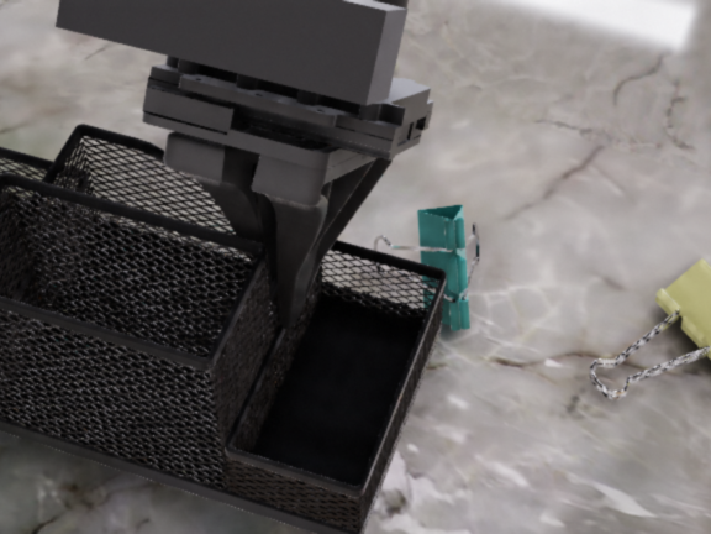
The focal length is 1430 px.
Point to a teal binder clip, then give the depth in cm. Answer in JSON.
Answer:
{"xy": [437, 251], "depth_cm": 61.8}

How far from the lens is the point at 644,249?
67.6cm

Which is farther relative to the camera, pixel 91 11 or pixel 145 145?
pixel 145 145

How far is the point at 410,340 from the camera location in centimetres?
57.9

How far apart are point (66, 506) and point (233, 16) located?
263 mm

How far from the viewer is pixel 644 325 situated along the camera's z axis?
64.6 centimetres

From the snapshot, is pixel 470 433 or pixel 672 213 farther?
pixel 672 213

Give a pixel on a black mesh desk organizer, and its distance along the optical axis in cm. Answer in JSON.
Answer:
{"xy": [259, 418], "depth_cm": 54.8}

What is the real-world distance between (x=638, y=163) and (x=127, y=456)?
30.9 cm

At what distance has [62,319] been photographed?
470mm

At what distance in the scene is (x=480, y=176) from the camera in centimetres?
70.2

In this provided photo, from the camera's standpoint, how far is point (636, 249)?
2.218 feet

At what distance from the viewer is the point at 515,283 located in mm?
658

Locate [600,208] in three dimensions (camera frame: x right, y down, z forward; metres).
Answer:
(0.118, -0.028, 0.692)

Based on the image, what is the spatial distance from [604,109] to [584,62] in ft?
0.120

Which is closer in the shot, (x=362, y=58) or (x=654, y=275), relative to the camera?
(x=362, y=58)

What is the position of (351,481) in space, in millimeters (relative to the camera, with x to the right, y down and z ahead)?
(-2, 81, 540)

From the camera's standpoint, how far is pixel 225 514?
22.41 inches

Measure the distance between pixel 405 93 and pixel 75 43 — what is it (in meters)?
0.329
